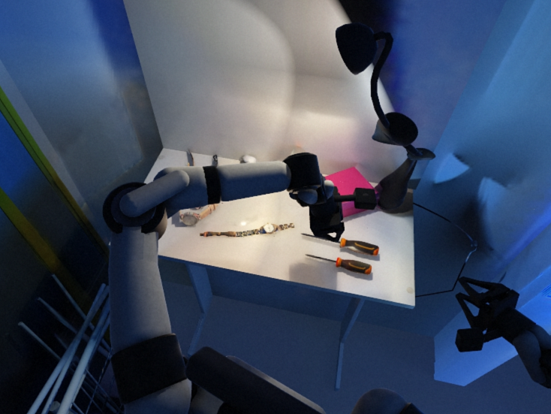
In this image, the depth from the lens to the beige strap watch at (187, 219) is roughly 101.0 centimetres.
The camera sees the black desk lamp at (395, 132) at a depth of 83.5 centimetres.
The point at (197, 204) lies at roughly 61.2 centimetres from the camera.
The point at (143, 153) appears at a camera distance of 130.0 centimetres.
